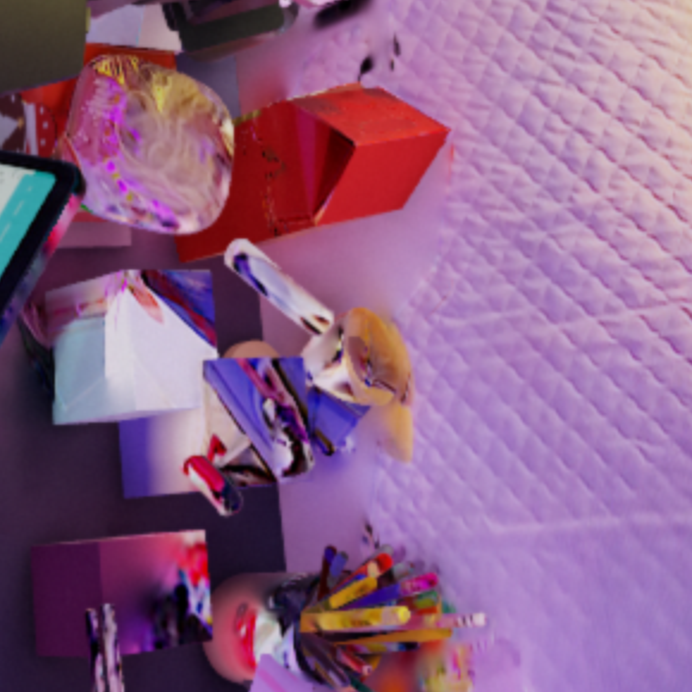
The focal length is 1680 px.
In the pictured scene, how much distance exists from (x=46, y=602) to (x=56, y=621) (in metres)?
0.016

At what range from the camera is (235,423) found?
1086 mm

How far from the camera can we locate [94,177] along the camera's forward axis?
1031mm

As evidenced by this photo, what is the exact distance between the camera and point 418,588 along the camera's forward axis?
109.8 centimetres

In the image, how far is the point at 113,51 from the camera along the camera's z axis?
105.7 centimetres

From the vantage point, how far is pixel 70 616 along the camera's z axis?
106.6 cm

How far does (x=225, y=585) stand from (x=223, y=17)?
40.4cm

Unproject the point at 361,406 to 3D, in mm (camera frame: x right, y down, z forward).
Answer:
(11, 41, 1150)

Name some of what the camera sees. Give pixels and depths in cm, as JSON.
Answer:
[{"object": "clear plastic packet", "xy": [177, 132], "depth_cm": 106.3}, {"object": "pen holder", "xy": [261, 621], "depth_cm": 113.0}]

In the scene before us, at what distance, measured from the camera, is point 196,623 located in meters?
1.080

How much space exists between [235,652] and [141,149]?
35.0 cm

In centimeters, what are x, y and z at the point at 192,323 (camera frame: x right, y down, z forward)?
(-9.9, -1.5, 108.5)

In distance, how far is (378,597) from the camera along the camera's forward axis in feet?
3.690

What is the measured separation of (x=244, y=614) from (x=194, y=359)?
186 millimetres

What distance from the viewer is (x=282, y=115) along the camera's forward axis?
1.092m
